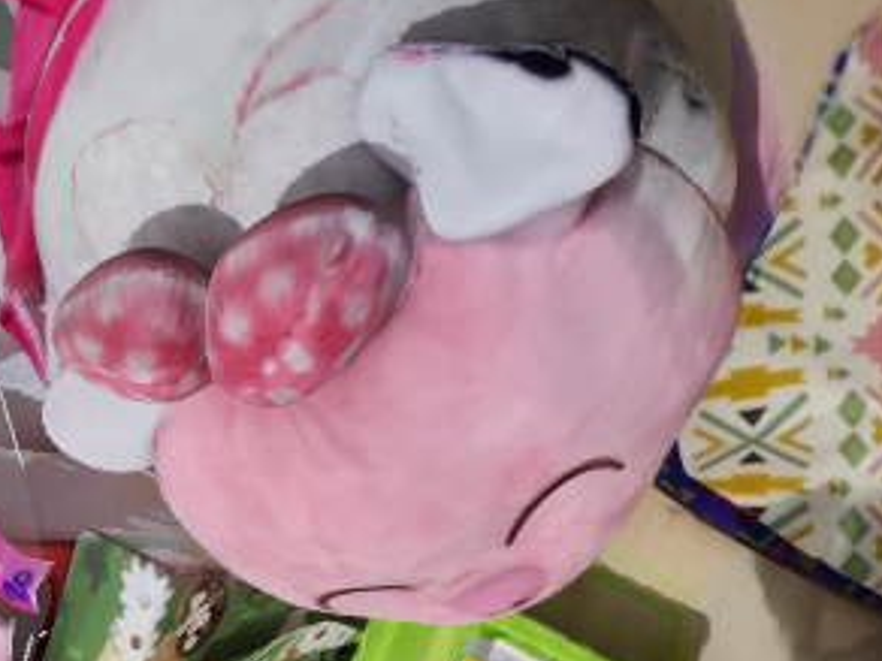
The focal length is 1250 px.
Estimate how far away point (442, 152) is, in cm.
39.4
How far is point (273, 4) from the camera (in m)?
0.42
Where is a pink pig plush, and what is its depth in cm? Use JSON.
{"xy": [472, 381], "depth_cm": 40.8}
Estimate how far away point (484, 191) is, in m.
0.39
